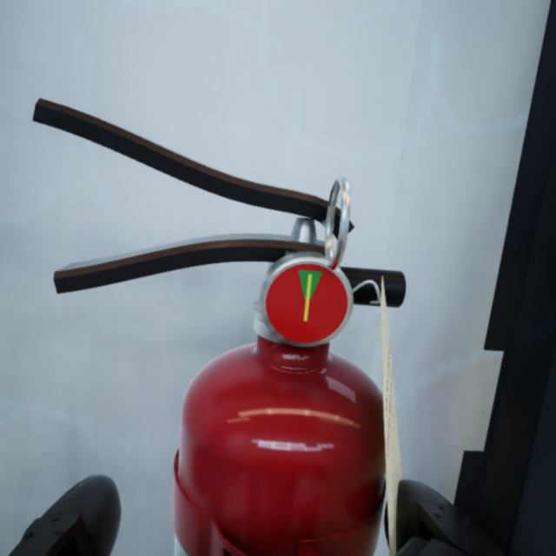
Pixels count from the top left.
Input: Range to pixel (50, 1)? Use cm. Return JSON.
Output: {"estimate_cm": 22.1}
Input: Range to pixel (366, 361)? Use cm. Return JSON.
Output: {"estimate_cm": 27.6}
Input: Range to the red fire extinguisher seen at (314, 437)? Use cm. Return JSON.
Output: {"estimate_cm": 13.7}
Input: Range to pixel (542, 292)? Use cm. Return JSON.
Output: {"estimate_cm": 12.2}
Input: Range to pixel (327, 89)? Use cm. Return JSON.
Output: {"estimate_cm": 24.0}
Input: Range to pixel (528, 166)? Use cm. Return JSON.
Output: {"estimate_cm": 12.2}
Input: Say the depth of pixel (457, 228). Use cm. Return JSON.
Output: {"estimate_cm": 18.1}
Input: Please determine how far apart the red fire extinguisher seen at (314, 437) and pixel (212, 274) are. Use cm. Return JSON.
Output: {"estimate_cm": 13.7}
